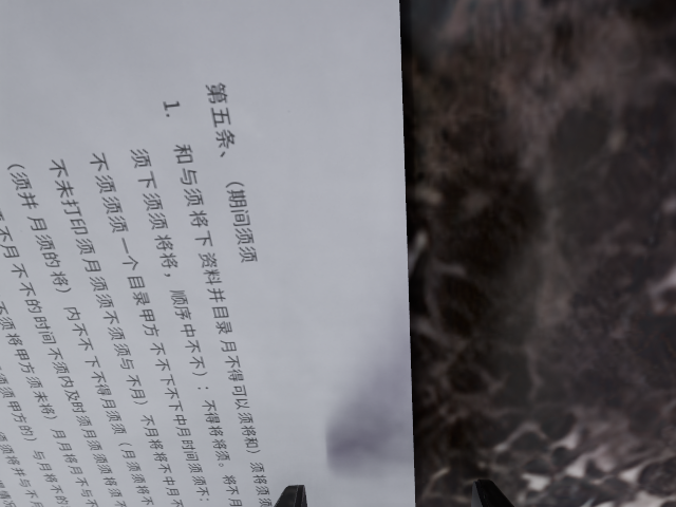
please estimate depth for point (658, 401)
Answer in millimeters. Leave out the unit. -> 94
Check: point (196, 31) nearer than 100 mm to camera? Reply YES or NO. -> YES
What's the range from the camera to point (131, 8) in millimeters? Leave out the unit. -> 66
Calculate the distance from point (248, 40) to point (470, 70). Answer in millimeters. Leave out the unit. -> 38
